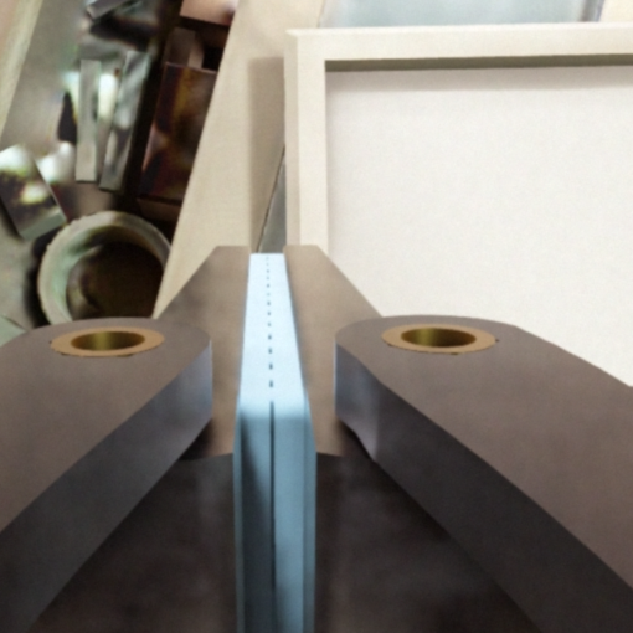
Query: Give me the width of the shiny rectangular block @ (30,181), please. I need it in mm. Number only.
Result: 17
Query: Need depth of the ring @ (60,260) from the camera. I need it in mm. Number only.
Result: 296
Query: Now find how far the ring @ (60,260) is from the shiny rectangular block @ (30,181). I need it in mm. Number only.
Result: 32
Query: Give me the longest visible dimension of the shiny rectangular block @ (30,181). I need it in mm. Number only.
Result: 31
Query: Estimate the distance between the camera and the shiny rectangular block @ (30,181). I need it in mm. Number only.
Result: 303
